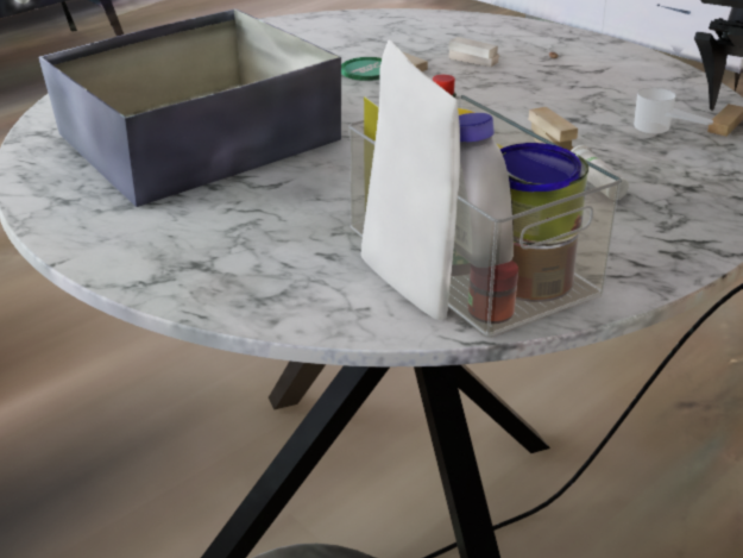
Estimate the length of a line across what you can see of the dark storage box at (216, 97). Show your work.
Physical span ≈ 38.1 cm
Edge pixels: (64, 138), (341, 65)
Span in pixels = √((341 - 64)² + (138 - 65)²) = 286 px
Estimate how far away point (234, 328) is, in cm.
94.2
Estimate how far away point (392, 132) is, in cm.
93.4
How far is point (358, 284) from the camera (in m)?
1.001
